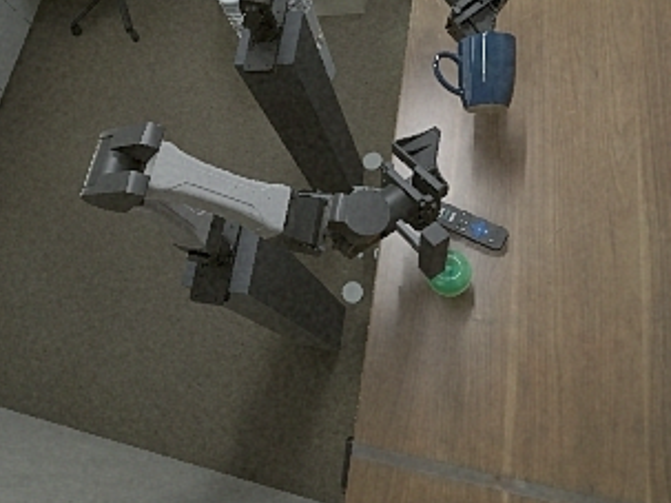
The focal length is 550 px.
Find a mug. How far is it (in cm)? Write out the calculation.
Position in the image: (490, 69)
Edge pixels: (473, 35), (473, 113)
Span in pixels = 113 − 35 = 78 px
Actual span ≈ 11.4 cm
Distance from the camera = focal length × actual span ÷ span in pixels = 550 × 11.4 ÷ 78 = 80.4 cm
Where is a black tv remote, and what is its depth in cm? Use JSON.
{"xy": [463, 224], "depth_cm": 90.8}
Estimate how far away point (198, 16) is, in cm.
253.1
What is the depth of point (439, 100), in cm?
102.9
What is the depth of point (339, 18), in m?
2.269
